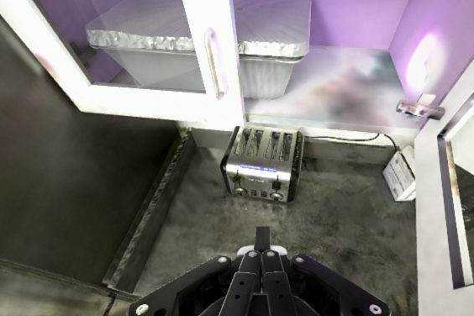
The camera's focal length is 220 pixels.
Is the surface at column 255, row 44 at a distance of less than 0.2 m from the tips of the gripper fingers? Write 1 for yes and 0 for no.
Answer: 0
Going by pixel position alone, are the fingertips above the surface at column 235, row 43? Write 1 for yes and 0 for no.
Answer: 0.
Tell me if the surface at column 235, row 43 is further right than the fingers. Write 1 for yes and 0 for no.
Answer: 0
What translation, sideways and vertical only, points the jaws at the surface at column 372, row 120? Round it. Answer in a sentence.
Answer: Shift it 0.21 m to the right and 0.09 m up.
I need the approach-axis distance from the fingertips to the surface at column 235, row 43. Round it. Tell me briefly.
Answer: 0.20 m along the approach axis.
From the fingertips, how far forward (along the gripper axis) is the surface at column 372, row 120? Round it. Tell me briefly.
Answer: 0.28 m from the fingertips.
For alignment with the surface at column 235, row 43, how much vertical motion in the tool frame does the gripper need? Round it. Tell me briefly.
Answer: Just 0.21 m up.
